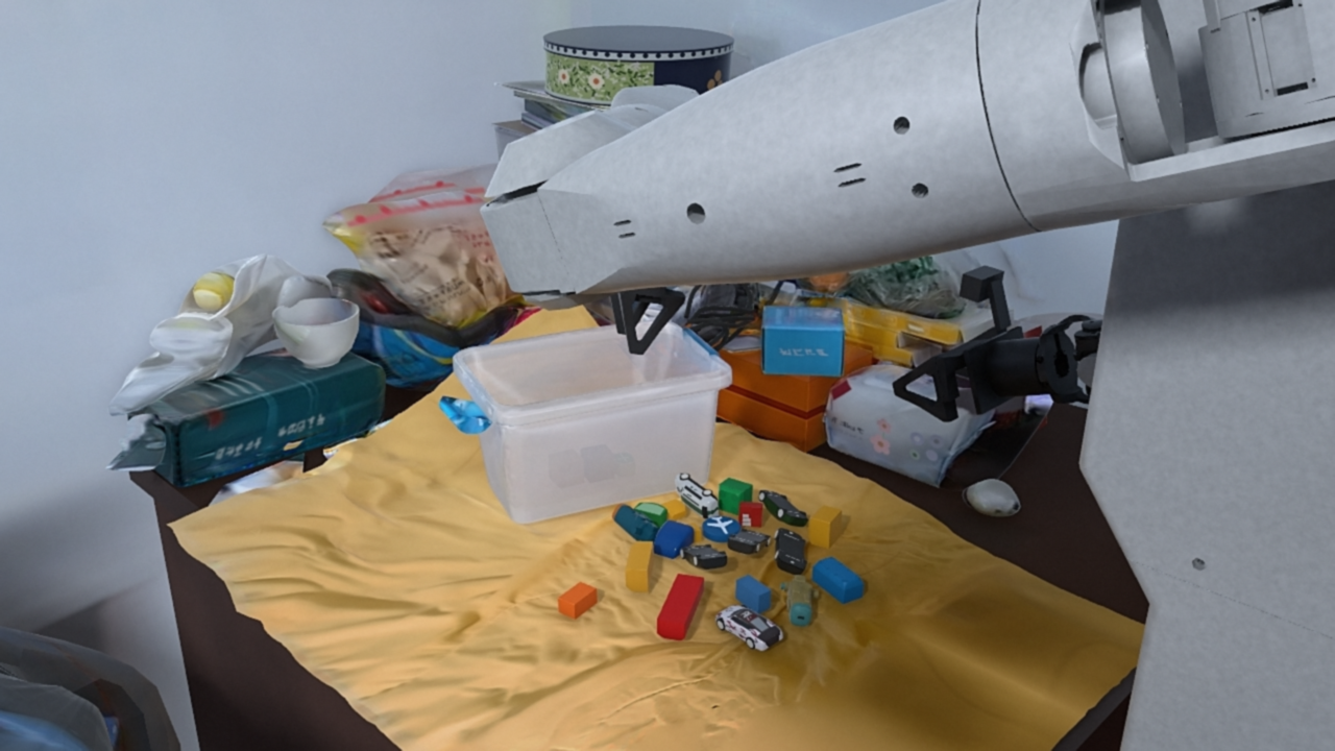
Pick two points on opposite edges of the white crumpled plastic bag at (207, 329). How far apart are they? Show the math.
Real span ≈ 24.8 cm
Edge pixels: (116, 393), (296, 268)
Span in the image = sqrt((296 - 116)^2 + (393 - 268)^2) = 219 px
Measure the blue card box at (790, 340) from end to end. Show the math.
Real span ≈ 9.7 cm
Edge pixels: (761, 340), (844, 342)
Span in the image = sqrt((844 - 761)^2 + (342 - 340)^2) = 83 px
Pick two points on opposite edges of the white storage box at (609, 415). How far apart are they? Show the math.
Real span ≈ 25.7 cm
Edge pixels: (478, 438), (717, 397)
Span in the image = sqrt((717 - 478)^2 + (438 - 397)^2) = 242 px
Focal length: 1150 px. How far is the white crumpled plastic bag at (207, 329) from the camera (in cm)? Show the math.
Depth = focal length * real span / span in the image = 1150 * 24.8 / 219 = 130.2 cm
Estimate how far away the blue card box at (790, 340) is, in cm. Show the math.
Depth = focal length * real span / span in the image = 1150 * 9.7 / 83 = 134.4 cm
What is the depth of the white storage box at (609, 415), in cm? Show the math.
Depth = focal length * real span / span in the image = 1150 * 25.7 / 242 = 122.1 cm
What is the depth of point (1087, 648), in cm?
100.7
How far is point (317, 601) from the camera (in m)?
1.049
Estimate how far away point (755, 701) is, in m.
0.936
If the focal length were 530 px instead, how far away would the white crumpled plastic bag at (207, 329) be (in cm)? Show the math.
Depth = focal length * real span / span in the image = 530 * 24.8 / 219 = 60.0 cm
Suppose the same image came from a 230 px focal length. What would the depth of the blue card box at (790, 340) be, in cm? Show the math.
Depth = focal length * real span / span in the image = 230 * 9.7 / 83 = 26.9 cm
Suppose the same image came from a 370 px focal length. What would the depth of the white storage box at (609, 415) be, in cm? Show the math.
Depth = focal length * real span / span in the image = 370 * 25.7 / 242 = 39.3 cm
